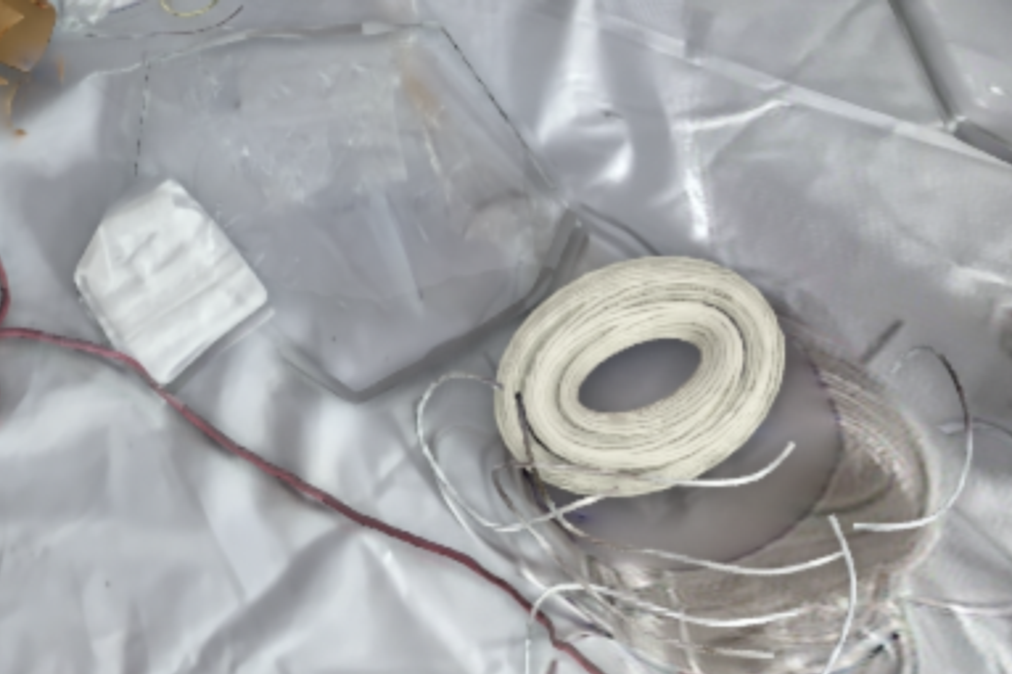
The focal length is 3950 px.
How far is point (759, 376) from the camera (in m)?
2.626
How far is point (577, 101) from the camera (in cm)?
276.6
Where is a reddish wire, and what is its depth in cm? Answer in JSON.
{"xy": [19, 331], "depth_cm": 270.0}
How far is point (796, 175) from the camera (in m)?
2.737
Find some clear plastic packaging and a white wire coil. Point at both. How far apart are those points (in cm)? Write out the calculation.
Clear plastic packaging: pixel (310, 188), depth ≈ 271.8 cm
White wire coil: pixel (653, 448), depth ≈ 260.4 cm
Offset in the image plane ≈ 29.4 cm
Depth offset = 271.8 - 260.4 = 11.4 cm
Straight-line distance = √(offset in the image plane² + depth offset²) = √(29.4² + 11.4²) = 31.5 cm
